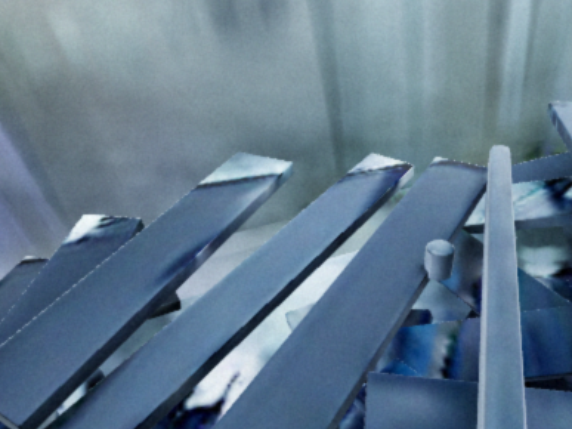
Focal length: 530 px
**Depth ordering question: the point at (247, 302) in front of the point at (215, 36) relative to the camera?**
yes

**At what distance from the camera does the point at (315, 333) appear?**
Roughly 5.1 inches.

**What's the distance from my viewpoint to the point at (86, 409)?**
Somewhere near 4.6 inches.

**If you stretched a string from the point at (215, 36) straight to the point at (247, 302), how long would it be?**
Straight line: 4.4 inches.

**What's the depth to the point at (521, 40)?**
Close to 9.2 inches.

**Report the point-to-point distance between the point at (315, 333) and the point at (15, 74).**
~6.1 inches

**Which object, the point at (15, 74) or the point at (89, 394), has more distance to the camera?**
The point at (15, 74) is the more distant one.

